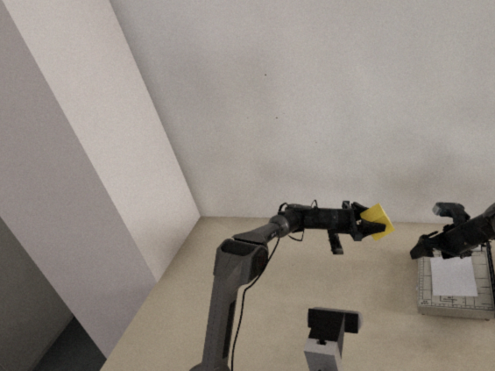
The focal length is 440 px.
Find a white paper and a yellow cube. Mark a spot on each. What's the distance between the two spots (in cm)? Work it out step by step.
White paper: at (453, 270), depth: about 116.6 cm
Yellow cube: at (370, 213), depth: about 117.5 cm
Offset in the image plane: about 26.5 cm
Depth offset = 117.5 - 116.6 = 0.9 cm
Straight-line distance = sqrt(offset in the image plane^2 + depth offset^2) = sqrt(26.5^2 + 0.9^2) = 26.5 cm
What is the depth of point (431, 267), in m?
1.189
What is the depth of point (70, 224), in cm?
138.8
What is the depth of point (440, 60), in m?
1.076
